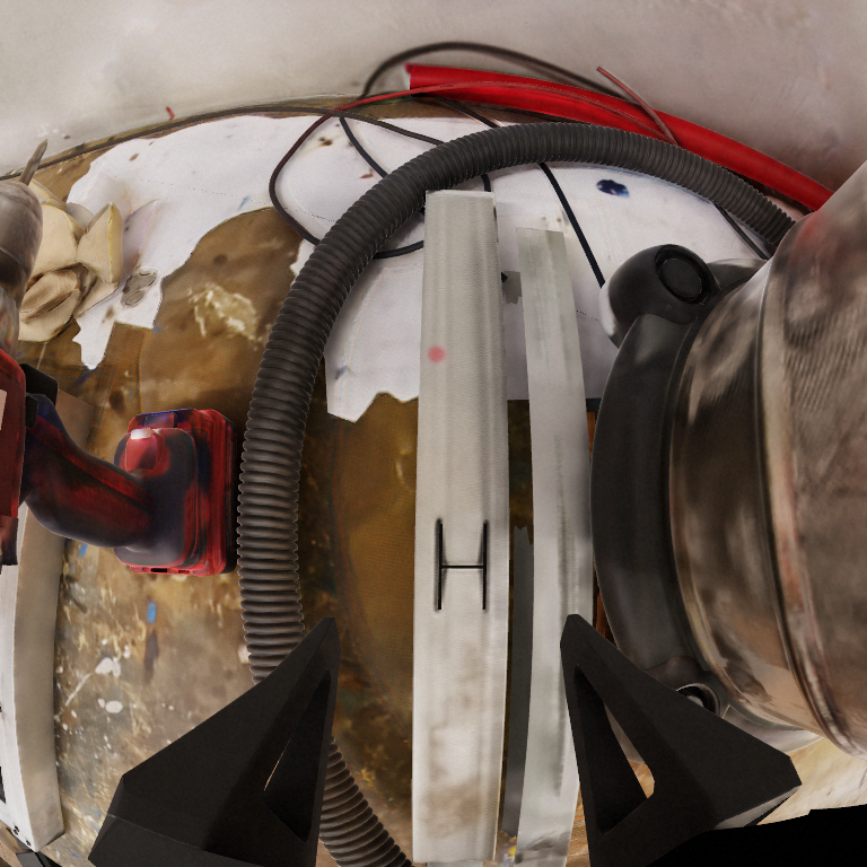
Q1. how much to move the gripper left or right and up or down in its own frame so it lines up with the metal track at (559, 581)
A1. It's 63 millimetres right and 66 millimetres down in the gripper's frame.

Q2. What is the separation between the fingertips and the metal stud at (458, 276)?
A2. My estimate: 219 millimetres.

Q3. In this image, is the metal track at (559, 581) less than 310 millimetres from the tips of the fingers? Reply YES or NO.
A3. YES.

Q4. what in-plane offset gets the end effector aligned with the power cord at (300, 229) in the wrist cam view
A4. Slide 118 millimetres left and 120 millimetres up.

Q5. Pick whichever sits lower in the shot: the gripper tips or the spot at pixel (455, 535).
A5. The gripper tips are lower in the shot.

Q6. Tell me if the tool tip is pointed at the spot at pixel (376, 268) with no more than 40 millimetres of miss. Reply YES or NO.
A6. NO.

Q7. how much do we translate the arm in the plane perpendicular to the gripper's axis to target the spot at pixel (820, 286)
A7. 130 millimetres right and 103 millimetres up.

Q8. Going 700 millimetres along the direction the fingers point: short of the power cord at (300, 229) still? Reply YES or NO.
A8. NO.

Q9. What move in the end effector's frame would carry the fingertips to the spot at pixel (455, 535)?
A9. In the end effector's own frame, reaching the spot at pixel (455, 535) takes a move of 6 millimetres right, 44 millimetres down and 104 millimetres forward.

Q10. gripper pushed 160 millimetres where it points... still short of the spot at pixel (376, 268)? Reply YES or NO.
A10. YES.

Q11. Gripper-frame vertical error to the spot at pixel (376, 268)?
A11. For the arm to point straight at the spot at pixel (376, 268), its up/down shift in the gripper frame is 84 millimetres up.

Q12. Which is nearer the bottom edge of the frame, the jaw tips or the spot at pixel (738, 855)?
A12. The spot at pixel (738, 855) is nearer the bottom of the frame than the jaw tips.

